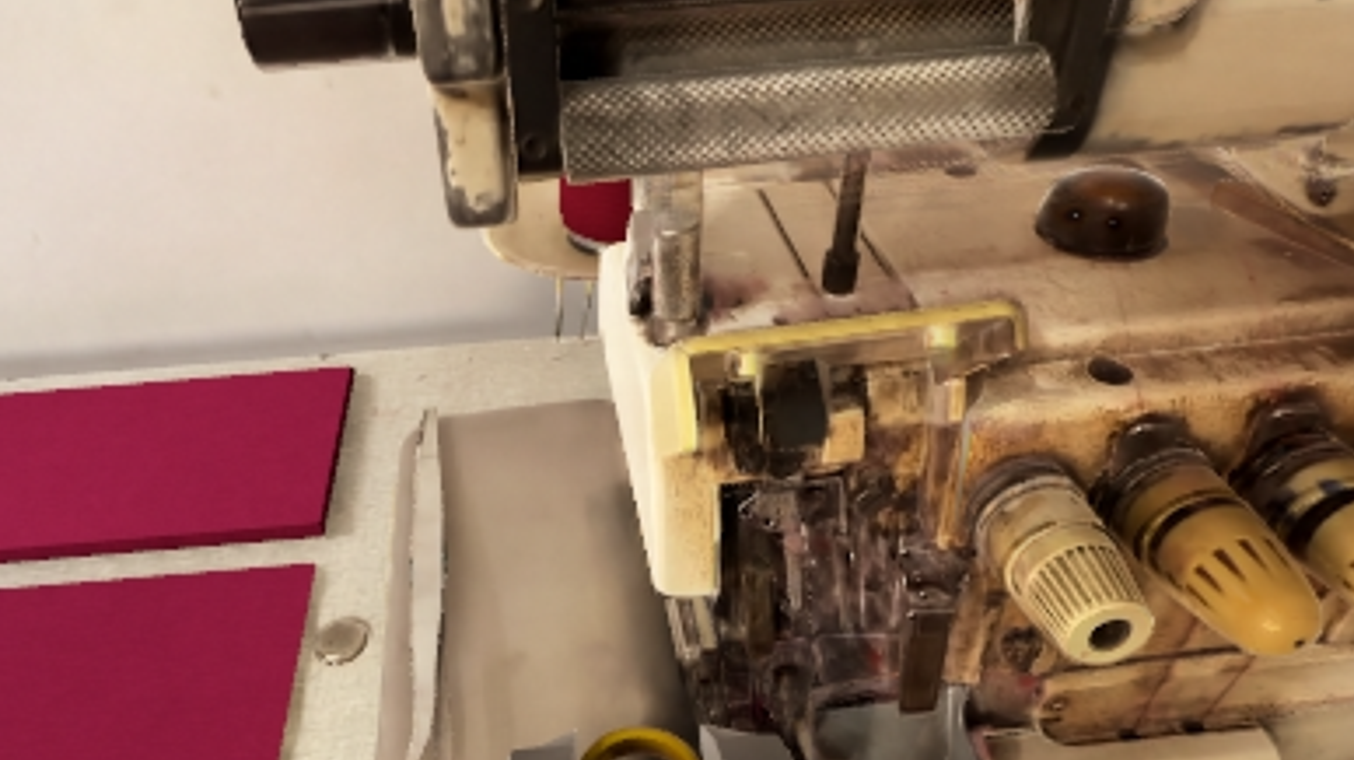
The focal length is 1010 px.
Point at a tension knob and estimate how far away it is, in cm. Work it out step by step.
Position in the image: (1086, 593)
Endpoints: (1009, 501), (1131, 654)
Span in pixels = sqrt((1131 - 1009)**2 + (654 - 501)**2) = 196 px
Actual span ~ 3.3 cm
Depth = focal length * actual span / span in pixels = 1010 * 3.3 / 196 = 17.0 cm
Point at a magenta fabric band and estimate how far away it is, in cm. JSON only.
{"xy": [127, 712], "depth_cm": 36.4}
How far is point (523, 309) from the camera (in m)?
0.604
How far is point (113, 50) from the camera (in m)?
0.497
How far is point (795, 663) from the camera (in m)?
0.225
